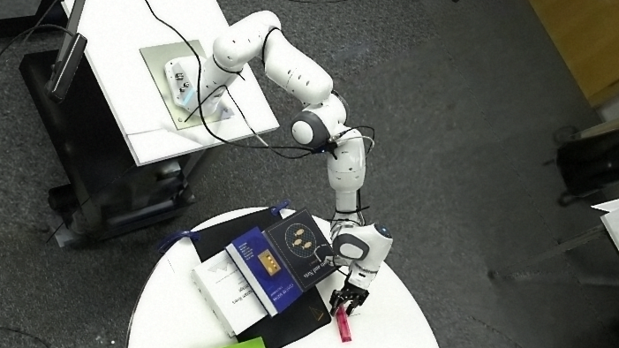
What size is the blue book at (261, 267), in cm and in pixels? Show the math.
True size ≈ 26.0 cm
Edge pixels: (240, 235), (287, 306)
Apparent size = √((287 - 240)² + (306 - 235)²) = 85 px
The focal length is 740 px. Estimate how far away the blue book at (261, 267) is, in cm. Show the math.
Depth = focal length · true size / apparent size = 740 · 26.0 / 85 = 226.4 cm
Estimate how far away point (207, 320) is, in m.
2.215
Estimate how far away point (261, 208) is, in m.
2.470
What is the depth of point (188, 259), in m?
2.265
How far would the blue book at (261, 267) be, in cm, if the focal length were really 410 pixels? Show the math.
Depth = focal length · true size / apparent size = 410 · 26.0 / 85 = 125.4 cm
